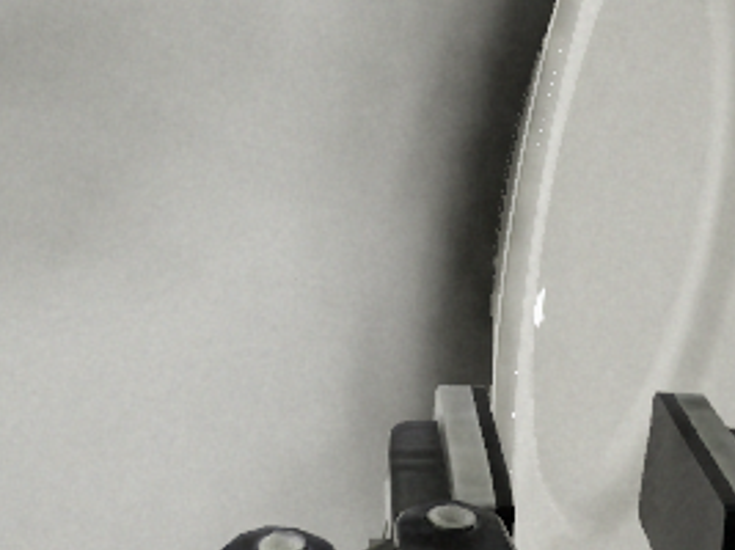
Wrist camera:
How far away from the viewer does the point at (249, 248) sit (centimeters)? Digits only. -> 17.6
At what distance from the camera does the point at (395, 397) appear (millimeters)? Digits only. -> 227
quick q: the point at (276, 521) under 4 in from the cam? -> No.
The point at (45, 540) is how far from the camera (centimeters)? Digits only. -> 14.9
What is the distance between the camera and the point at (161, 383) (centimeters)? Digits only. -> 16.4
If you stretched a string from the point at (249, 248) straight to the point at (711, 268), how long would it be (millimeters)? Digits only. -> 240
